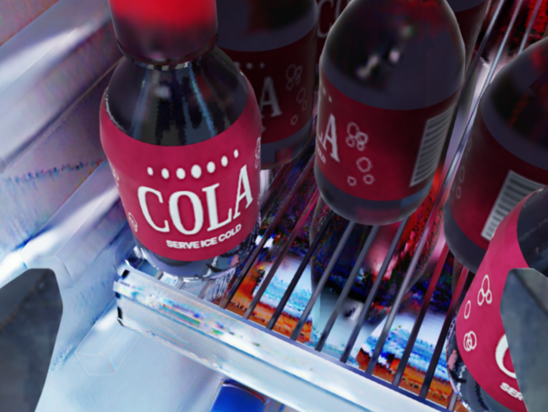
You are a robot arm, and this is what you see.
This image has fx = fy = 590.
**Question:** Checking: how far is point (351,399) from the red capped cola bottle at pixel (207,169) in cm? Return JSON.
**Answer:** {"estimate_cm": 9.0}

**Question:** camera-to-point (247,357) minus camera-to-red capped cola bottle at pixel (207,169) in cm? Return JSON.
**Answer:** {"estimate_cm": 3.7}

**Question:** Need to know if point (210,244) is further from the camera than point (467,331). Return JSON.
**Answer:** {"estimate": true}

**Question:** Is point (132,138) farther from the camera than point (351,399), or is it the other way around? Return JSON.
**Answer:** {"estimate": "point (351,399)"}

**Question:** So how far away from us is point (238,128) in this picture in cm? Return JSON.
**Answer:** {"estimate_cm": 17.6}

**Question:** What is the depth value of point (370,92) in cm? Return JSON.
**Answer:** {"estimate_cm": 19.2}

